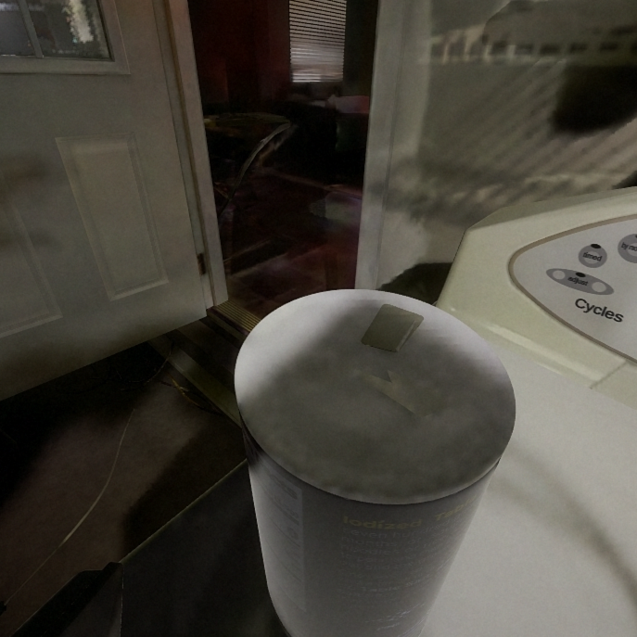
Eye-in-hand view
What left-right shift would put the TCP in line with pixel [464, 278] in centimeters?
13.3 right
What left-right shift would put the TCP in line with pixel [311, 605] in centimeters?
1.3 left
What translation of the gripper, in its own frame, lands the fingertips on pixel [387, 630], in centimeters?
1.3 right; 5.4 down; 6.0 forward
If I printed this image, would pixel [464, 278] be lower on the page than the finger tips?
no
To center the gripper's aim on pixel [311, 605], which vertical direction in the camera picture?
down
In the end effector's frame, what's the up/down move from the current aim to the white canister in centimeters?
0.6 up
